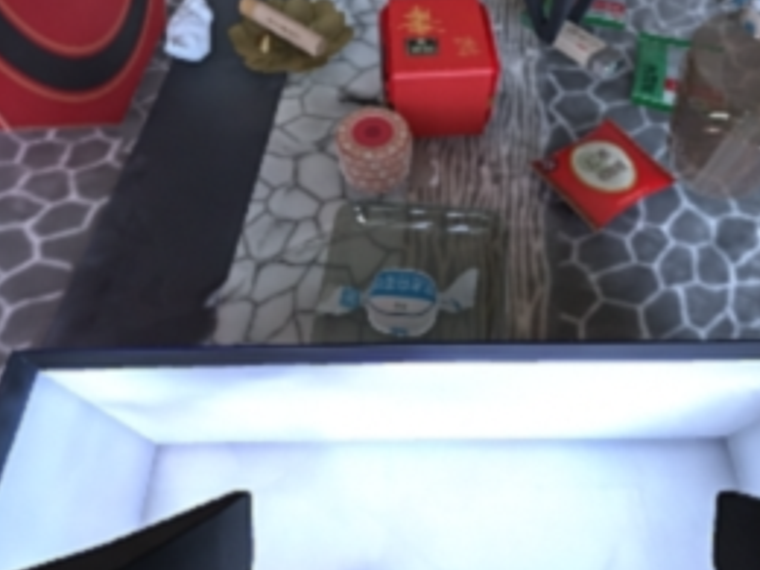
Q: The gripper must shift which way to line up with the red snack packet at pixel (606, 179), left or right?
A: right
Q: The gripper must shift which way to line up with the point at (182, 454), left or right?
A: left
Q: The gripper must shift which way to line up with the point at (749, 477), left or right?
A: right
Q: In the approach direction, what's the distance between the fingertips and the red snack packet at pixel (606, 179)? In m, please.
A: 0.258
Q: Give me the fingertip distance to the small red box at pixel (437, 68). In m, please.
A: 0.283
